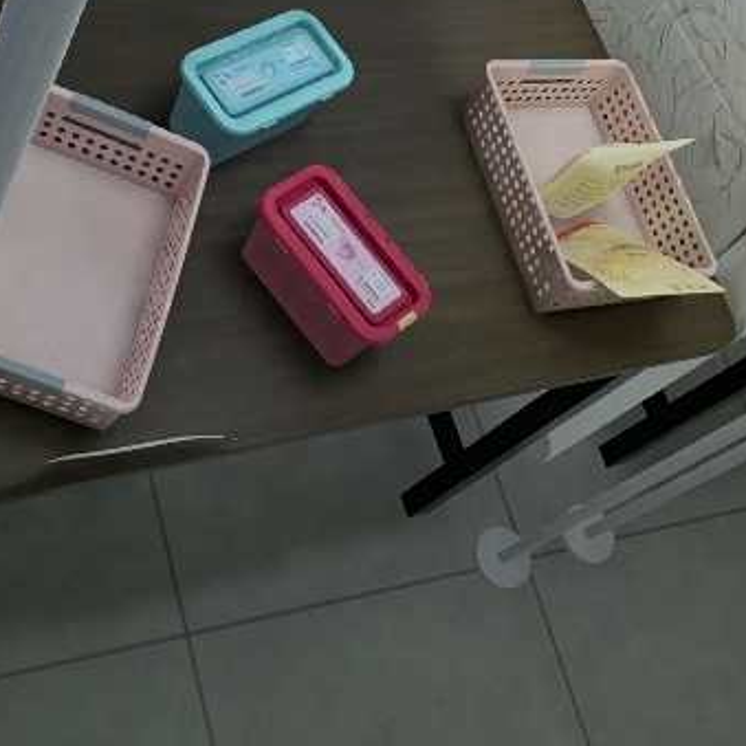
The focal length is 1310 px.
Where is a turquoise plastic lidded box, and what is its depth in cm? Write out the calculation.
Location: (258, 97)
Edges: (169, 124), (336, 43)
Span in the image = √((336 − 169)² + (124 − 43)²) = 186 px
Actual span ≈ 19.6 cm
Depth = focal length × actual span ÷ span in the image = 1310 × 19.6 ÷ 186 = 138.0 cm
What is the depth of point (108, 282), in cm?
126.3
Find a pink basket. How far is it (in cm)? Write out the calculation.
Location: (64, 291)
Edges: (30, 404), (144, 121)
Span in the image = √((144 − 30)² + (404 − 121)²) = 305 px
Actual span ≈ 28.9 cm
Depth = focal length × actual span ÷ span in the image = 1310 × 28.9 ÷ 305 = 124.1 cm
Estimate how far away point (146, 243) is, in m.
1.301
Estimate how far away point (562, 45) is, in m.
1.686
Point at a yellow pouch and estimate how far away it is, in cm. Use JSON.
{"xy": [573, 185], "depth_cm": 145.8}
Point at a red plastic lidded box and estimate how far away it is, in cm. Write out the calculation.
Location: (331, 227)
Edges: (269, 189), (389, 338)
Span in the image = √((389 − 269)² + (338 − 189)²) = 191 px
Actual span ≈ 18.3 cm
Depth = focal length × actual span ÷ span in the image = 1310 × 18.3 ÷ 191 = 125.5 cm
